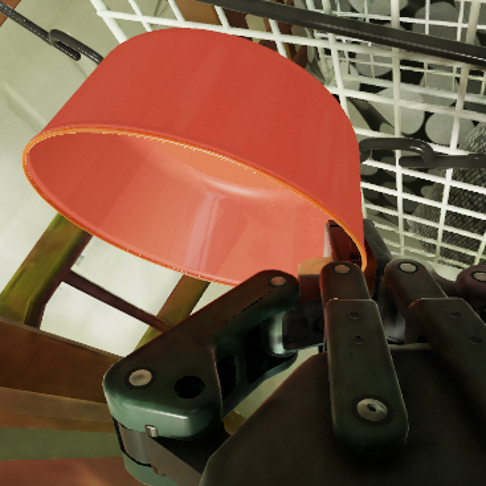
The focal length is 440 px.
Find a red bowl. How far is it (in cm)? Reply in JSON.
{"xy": [268, 147], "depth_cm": 10.9}
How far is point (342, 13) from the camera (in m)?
0.405
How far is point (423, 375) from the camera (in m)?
0.090
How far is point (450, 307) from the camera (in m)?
0.098
